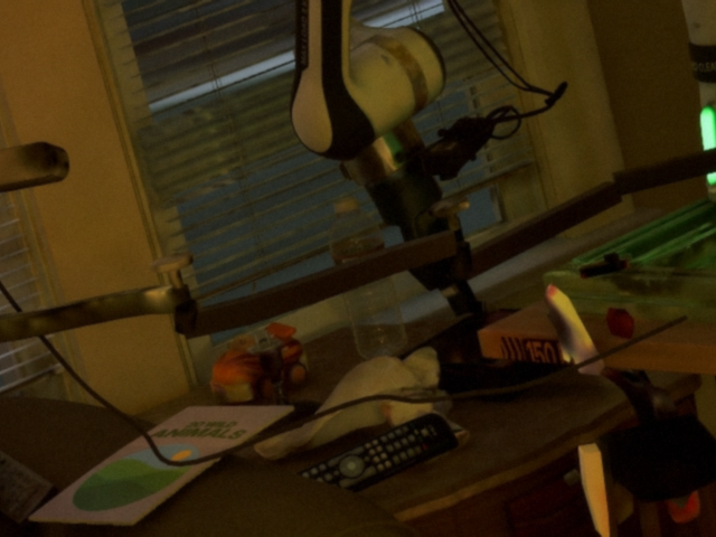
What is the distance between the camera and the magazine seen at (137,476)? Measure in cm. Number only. 286
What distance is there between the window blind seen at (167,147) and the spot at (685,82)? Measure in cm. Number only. 82
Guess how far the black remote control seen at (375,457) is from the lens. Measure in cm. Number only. 309
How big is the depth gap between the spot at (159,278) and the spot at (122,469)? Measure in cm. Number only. 82
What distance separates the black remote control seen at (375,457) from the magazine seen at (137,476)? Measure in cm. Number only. 32
